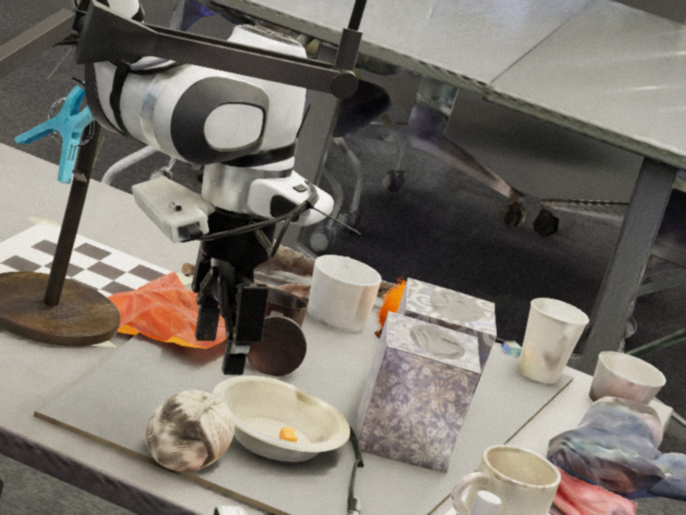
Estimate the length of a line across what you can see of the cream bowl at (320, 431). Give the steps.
Physical size ≈ 15.1 cm
Edge pixels: (213, 389), (334, 449)
Size in pixels = √((334 - 213)² + (449 - 389)²) = 135 px
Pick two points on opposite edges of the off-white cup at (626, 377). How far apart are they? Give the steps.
Physical size ≈ 9.3 cm
Edge pixels: (594, 376), (665, 380)
Size in pixels = √((665 - 594)² + (380 - 376)²) = 71 px
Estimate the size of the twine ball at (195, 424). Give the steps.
Physical size ≈ 9.3 cm
Edge pixels: (158, 463), (221, 399)
Size in pixels = √((221 - 158)² + (463 - 399)²) = 90 px
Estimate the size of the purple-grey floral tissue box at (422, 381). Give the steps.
Physical size ≈ 16.5 cm
Edge pixels: (398, 461), (439, 326)
Size in pixels = √((439 - 398)² + (461 - 326)²) = 141 px
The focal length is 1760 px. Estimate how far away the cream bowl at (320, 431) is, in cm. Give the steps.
Depth = focal length × physical size / size in pixels = 1760 × 15.1 / 135 = 196.9 cm
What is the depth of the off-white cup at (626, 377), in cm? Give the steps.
Depth = focal length × physical size / size in pixels = 1760 × 9.3 / 71 = 230.5 cm
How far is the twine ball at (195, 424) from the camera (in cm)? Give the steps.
Depth = focal length × physical size / size in pixels = 1760 × 9.3 / 90 = 181.9 cm
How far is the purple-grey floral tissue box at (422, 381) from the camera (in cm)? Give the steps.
Depth = focal length × physical size / size in pixels = 1760 × 16.5 / 141 = 206.0 cm
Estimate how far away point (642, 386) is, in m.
2.26
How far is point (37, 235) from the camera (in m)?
2.30
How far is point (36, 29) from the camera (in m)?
1.40
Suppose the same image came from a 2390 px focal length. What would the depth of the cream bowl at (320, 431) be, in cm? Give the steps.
Depth = focal length × physical size / size in pixels = 2390 × 15.1 / 135 = 267.3 cm
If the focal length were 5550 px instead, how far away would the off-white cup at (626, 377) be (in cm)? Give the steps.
Depth = focal length × physical size / size in pixels = 5550 × 9.3 / 71 = 727.0 cm
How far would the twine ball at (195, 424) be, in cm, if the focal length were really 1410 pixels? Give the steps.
Depth = focal length × physical size / size in pixels = 1410 × 9.3 / 90 = 145.7 cm
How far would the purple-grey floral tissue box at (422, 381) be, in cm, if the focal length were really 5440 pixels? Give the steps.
Depth = focal length × physical size / size in pixels = 5440 × 16.5 / 141 = 636.6 cm
